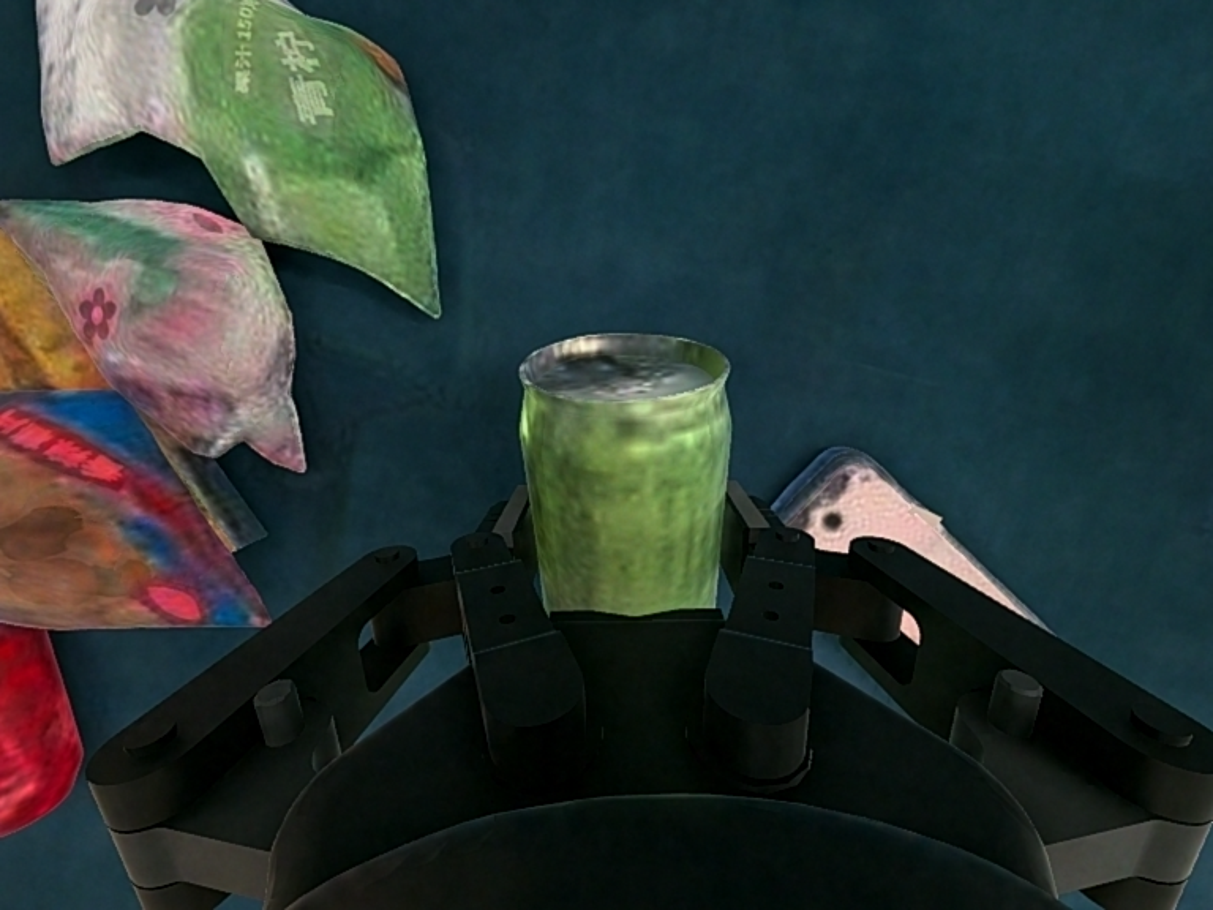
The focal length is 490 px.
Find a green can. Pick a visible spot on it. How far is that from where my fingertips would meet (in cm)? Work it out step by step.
Where the fingertips would meet: pixel (627, 515), depth ≈ 15.3 cm
Green can: pixel (612, 409), depth ≈ 10.2 cm
Ahead = object depth − fingertip depth = 10.2 − 15.3 = -5.1 cm
Right of the fingertips ≈ -0.5 cm
Down from the fingertips ≈ -2.9 cm
Total distance = √(ahead² + right² + down²) = √((-5.1)² + (-0.5)² + (-2.9)²) = 5.9 cm
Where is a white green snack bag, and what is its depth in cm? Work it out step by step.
Position in the image: (359, 179)
Edge pixels: (223, 194), (298, 9)
Size in pixels = √((298 − 223)² + (194 − 9)²) = 200 px
Physical size ≈ 6.8 cm
Distance from the camera = focal length × physical size / size in pixels = 490 × 6.8 / 200 = 16.7 cm
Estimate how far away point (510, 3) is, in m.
0.20
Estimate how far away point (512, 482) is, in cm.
22.6
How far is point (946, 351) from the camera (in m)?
0.22
